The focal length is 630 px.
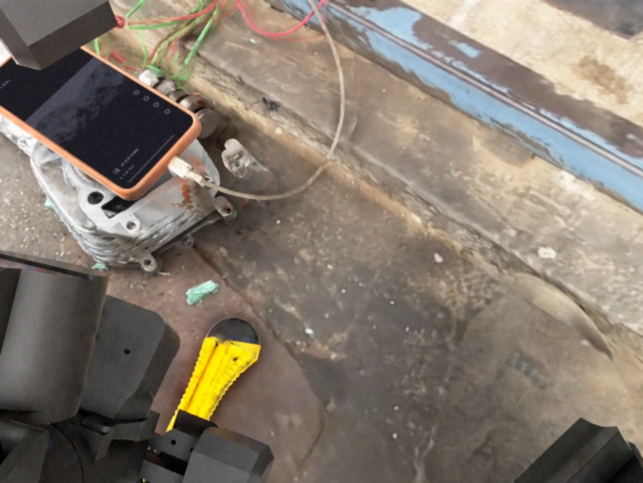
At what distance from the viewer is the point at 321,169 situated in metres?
0.50

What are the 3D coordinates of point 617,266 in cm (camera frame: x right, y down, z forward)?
(21.9, 1.8, 46.6)

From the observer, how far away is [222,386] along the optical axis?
0.47 meters

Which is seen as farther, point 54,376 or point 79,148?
point 79,148

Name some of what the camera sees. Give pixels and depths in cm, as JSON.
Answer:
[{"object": "charging cable", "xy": [222, 189], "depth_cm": 45.3}, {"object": "small white plug", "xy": [182, 168], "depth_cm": 45.0}, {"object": "yellow utility knife", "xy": [208, 380], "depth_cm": 47.4}, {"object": "phone", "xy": [105, 97], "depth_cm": 47.6}]

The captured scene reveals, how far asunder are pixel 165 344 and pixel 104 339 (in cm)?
3.1

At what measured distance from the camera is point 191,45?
0.58 m

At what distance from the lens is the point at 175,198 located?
1.636ft

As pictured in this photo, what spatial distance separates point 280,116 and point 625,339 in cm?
33.2

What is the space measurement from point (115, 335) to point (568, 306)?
1.093 feet

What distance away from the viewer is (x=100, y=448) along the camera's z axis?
0.30 meters

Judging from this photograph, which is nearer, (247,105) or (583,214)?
(583,214)

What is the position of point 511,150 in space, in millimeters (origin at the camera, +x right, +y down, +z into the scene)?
(153, -73, 508)

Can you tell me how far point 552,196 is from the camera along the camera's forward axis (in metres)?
0.49

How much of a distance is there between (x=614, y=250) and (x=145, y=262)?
0.37m

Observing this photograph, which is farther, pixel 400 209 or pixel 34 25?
pixel 400 209

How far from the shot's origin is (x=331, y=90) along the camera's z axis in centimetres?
54.6

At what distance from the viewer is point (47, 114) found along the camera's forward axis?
0.47 m
